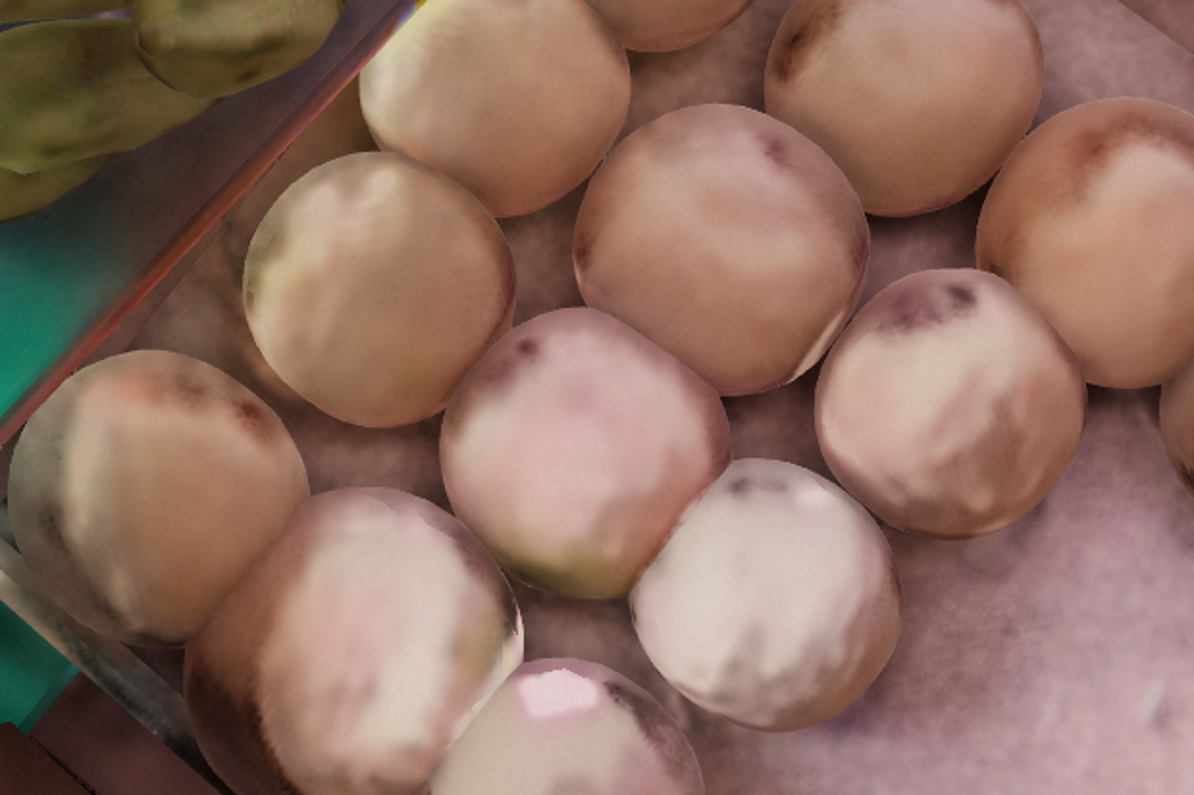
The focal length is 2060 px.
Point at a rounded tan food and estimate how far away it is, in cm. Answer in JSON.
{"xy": [122, 472], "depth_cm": 53.2}
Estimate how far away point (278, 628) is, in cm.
52.8
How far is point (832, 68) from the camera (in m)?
0.56
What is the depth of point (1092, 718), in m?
0.55
